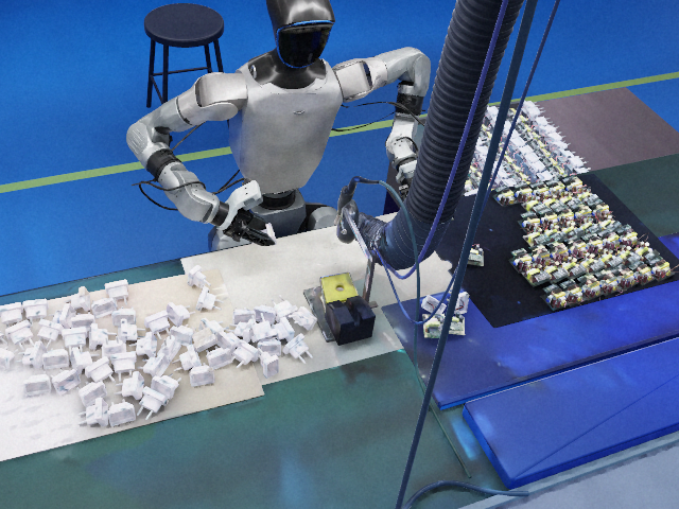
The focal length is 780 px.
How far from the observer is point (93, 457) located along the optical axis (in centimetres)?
129.2

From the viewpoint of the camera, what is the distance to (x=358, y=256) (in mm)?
1693

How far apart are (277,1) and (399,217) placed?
17.34 inches

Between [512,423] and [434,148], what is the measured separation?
51.1cm

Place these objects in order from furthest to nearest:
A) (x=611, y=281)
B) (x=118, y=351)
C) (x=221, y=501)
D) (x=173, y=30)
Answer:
(x=173, y=30)
(x=611, y=281)
(x=118, y=351)
(x=221, y=501)

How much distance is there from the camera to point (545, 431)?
4.503ft

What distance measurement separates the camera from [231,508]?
1.249m

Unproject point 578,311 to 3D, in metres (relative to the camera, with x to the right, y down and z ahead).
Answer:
(0.496, 0.118, 1.629)

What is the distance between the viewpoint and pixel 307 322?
150.9cm

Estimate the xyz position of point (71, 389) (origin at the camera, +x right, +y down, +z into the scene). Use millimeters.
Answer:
(-473, 239, 1379)

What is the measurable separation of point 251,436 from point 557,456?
0.523m

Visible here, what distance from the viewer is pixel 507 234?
5.846ft

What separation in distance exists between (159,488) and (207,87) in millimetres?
734

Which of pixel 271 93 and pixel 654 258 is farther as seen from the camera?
pixel 654 258

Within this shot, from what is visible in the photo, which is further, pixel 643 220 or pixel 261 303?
pixel 643 220

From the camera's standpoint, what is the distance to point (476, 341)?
1544 millimetres

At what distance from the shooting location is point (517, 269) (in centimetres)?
169.3

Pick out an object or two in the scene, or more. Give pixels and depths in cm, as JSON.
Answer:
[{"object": "blue panel", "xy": [612, 405], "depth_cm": 142.5}, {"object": "white plug housing", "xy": [93, 393], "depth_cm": 136.9}, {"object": "dark fixture", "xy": [342, 326], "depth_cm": 146.3}]
